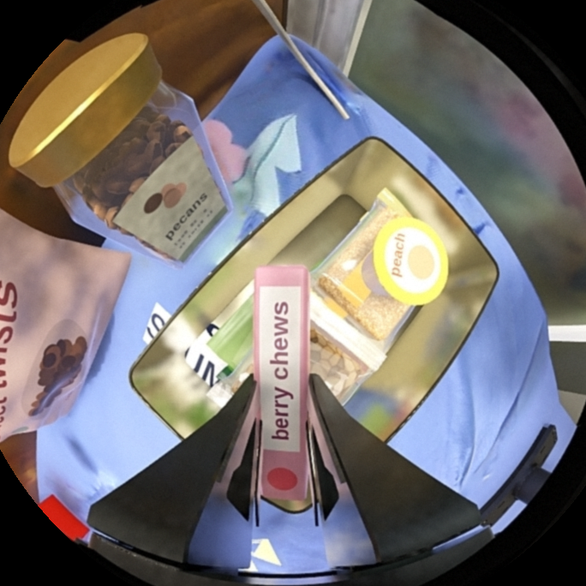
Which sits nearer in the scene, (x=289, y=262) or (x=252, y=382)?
(x=252, y=382)

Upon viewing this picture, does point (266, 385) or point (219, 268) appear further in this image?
point (219, 268)

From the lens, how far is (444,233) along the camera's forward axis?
0.139m

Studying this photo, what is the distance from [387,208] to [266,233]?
7.9 centimetres

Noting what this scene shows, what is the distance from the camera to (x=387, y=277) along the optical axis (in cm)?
9.2

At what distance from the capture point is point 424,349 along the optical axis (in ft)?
0.462

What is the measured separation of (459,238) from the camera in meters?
0.130

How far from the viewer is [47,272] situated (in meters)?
0.089

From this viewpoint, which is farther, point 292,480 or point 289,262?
point 289,262

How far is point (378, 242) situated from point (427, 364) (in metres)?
0.087

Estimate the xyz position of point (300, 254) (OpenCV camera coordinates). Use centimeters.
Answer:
(0.6, -3.1, 18.9)

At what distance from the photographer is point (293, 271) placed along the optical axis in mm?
87

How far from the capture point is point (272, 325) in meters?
0.087

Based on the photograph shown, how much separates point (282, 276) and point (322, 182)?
0.072 meters

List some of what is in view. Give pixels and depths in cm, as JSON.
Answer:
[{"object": "pink box", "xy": [287, 385], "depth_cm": 8.5}, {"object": "jelly cup", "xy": [420, 252], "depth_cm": 9.4}, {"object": "white cord", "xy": [326, 92], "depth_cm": 18.7}]

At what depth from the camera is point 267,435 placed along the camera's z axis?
3.30 inches

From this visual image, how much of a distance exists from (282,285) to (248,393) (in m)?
0.041

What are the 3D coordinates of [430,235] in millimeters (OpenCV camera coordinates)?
(64, -27, 95)
